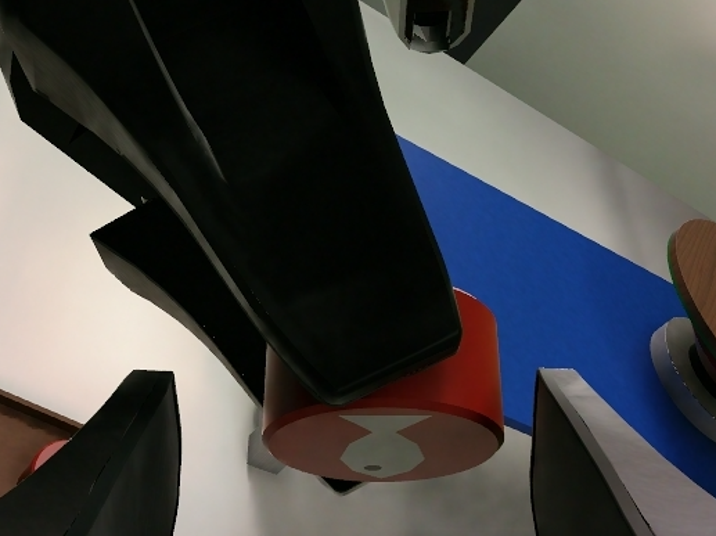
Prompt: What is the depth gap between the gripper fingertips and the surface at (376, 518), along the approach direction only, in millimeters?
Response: ~309 millimeters

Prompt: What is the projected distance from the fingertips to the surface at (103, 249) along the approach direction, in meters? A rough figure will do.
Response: ~0.05 meters

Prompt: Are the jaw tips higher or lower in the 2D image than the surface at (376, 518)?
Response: higher

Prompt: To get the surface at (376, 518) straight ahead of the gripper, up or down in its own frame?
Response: down

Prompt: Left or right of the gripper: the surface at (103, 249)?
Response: left

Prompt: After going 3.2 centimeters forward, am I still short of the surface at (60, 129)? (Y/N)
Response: Y

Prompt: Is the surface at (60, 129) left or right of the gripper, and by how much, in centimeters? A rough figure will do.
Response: left by 6 centimeters

